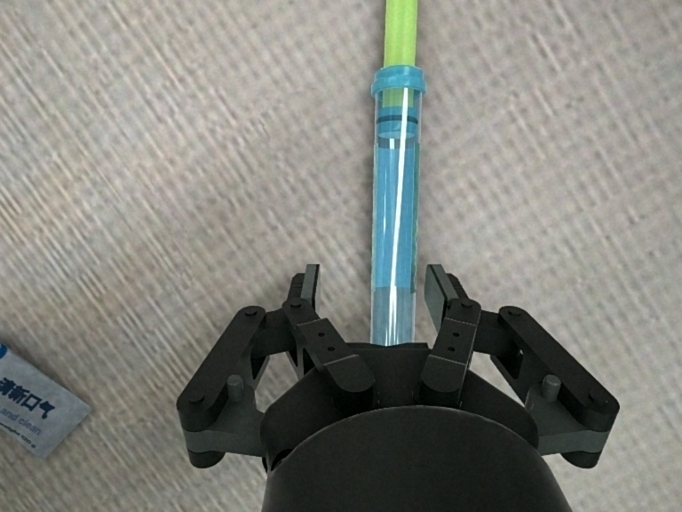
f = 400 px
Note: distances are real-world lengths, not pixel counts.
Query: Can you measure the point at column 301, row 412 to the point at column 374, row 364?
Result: 3.2 cm
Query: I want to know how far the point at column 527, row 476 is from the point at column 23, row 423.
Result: 31.5 cm
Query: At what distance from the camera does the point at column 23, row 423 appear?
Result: 26.2 cm
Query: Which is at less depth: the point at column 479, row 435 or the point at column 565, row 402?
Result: the point at column 479, row 435
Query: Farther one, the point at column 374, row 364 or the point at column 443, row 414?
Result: the point at column 374, row 364
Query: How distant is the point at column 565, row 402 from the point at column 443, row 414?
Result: 6.7 cm
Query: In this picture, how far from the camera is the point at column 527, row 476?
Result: 7.8 cm
